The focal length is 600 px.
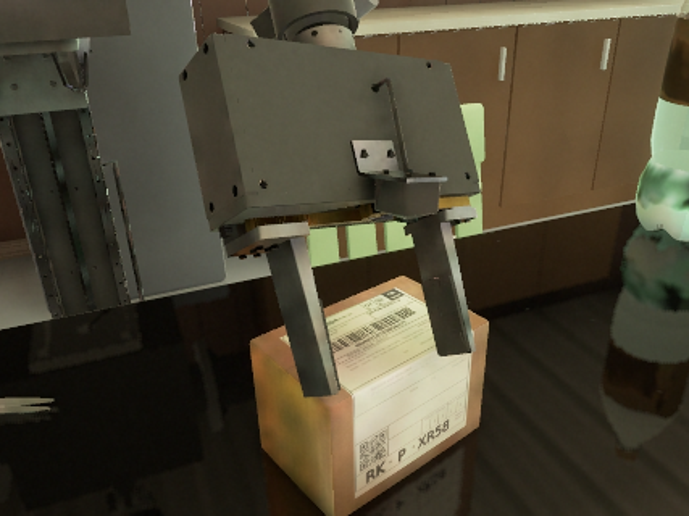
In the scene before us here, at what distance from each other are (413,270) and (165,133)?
4.773 feet

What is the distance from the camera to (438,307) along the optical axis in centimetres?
34.7

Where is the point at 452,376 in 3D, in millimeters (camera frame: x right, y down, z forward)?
(70, 77, 389)

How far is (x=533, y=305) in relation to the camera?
1.914 feet

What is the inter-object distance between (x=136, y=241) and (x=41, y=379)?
1577 millimetres

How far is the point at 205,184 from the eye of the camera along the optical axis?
292 millimetres

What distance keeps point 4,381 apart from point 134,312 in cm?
13.0

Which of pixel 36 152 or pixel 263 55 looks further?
pixel 36 152

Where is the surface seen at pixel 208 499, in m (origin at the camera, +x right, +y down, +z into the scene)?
(-0.086, 0.154, 0.382)

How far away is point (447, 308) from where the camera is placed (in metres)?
0.34

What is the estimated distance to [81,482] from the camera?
1.302 ft

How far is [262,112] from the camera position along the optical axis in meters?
0.28

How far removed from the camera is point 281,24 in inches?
12.71

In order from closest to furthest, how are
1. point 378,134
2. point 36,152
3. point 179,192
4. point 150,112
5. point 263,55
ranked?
point 263,55
point 378,134
point 36,152
point 150,112
point 179,192

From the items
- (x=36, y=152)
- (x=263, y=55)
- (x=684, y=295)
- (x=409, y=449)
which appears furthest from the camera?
(x=36, y=152)

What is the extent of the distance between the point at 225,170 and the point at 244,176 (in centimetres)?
1.6

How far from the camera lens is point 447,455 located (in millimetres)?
410

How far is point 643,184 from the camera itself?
708 millimetres

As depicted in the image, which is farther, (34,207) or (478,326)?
(34,207)

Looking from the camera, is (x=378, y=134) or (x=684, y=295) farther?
(x=684, y=295)

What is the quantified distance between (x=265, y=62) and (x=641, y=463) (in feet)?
1.14

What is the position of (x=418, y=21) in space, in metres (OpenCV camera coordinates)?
(0.258, -0.821, 2.081)

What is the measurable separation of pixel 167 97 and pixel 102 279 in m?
0.89
